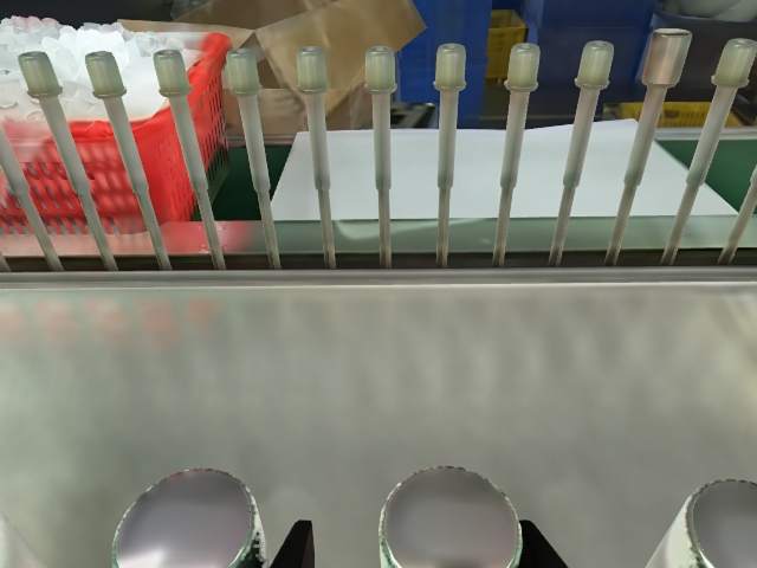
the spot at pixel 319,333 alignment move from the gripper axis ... 55 mm to the left, then 147 mm down
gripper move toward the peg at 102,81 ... 207 mm to the left, then 41 mm up, then 340 mm forward
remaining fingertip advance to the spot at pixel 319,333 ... 296 mm
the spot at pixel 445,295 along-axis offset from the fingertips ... 342 mm
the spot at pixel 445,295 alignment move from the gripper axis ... 52 mm to the right, then 138 mm down
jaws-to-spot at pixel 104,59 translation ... 202 mm to the left, then 56 mm up, then 341 mm forward
